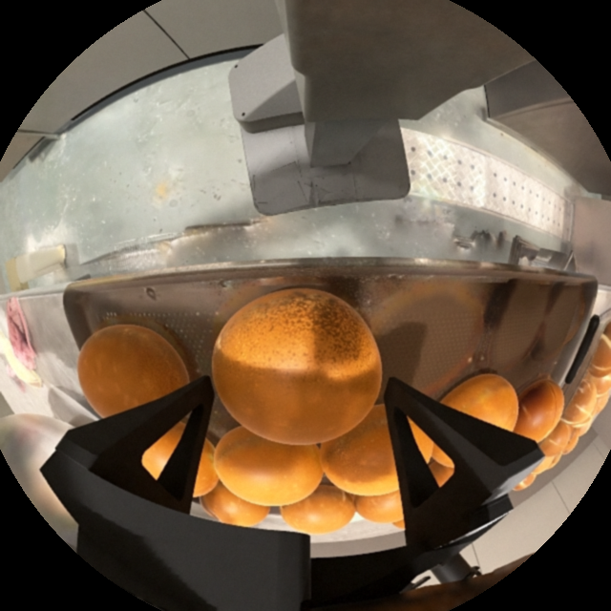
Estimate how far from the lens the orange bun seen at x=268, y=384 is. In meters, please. Approx. 0.093 m
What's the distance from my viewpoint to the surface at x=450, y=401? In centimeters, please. Approx. 16.3 cm
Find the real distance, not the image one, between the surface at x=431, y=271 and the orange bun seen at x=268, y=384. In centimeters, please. Approx. 11.0 cm
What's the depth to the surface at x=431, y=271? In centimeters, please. Approx. 12.4 cm
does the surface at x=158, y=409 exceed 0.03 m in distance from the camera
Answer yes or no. Yes
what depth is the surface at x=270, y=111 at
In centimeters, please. Approx. 44.1 cm
